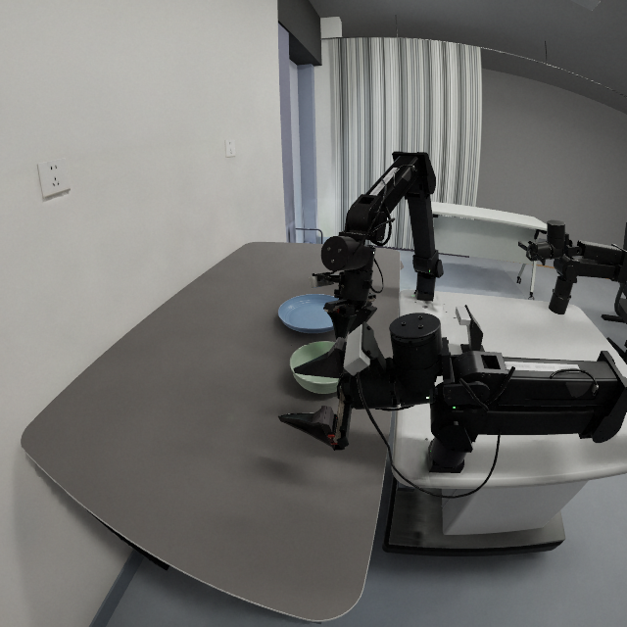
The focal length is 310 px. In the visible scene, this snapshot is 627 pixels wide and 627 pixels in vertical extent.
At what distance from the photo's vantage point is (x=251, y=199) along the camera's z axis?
1.538 metres

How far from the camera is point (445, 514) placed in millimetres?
810

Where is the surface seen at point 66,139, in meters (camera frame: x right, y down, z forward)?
(-0.591, -0.415, 0.485)

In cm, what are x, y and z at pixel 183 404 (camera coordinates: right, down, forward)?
(-26.4, 18.4, 57.2)

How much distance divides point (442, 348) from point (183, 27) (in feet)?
4.289

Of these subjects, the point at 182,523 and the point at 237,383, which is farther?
the point at 237,383

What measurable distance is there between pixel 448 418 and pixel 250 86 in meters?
1.689

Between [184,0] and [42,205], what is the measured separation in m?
0.943

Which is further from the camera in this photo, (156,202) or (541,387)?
(156,202)

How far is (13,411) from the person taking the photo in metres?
0.429

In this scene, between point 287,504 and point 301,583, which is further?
point 287,504

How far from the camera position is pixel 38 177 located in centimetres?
44.5

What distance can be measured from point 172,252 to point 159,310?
214 mm

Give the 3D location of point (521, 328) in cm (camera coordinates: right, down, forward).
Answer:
(60.4, 4.4, 75.5)

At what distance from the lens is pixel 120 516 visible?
0.341 metres

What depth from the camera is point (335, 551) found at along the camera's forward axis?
0.325 meters

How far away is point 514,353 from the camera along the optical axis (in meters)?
0.663

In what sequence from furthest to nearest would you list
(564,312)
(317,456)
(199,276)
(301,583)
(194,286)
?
(199,276)
(194,286)
(564,312)
(317,456)
(301,583)

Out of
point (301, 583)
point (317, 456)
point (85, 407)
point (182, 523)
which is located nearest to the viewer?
point (301, 583)

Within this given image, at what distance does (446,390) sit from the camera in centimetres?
33.5

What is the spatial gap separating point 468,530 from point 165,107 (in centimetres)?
171.0

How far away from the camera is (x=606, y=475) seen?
32.8 centimetres

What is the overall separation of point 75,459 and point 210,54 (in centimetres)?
143.5
